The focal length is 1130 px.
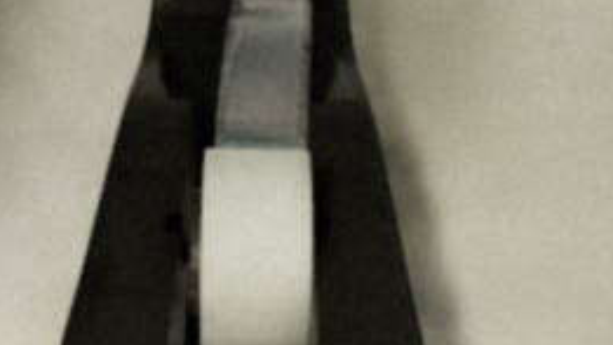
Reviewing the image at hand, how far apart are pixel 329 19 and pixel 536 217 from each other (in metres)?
0.073

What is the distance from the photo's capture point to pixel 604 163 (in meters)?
0.295

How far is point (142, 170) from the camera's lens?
22.2 centimetres

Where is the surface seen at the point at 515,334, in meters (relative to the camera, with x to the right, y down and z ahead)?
(0.049, 0.038, 0.264)

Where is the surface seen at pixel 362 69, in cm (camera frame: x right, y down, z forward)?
(1.5, -2.8, 31.0)

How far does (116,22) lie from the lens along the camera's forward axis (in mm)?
316

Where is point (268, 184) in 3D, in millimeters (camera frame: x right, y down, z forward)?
(-7, 2, 207)

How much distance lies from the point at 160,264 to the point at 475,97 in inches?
5.05

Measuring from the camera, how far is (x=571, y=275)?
0.275 meters

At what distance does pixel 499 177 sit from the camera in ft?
0.955

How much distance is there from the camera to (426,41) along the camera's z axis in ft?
1.041

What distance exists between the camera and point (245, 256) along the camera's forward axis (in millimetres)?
202

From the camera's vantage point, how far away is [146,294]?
201 mm

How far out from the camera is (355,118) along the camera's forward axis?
23.6 cm

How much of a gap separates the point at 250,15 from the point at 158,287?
0.080m
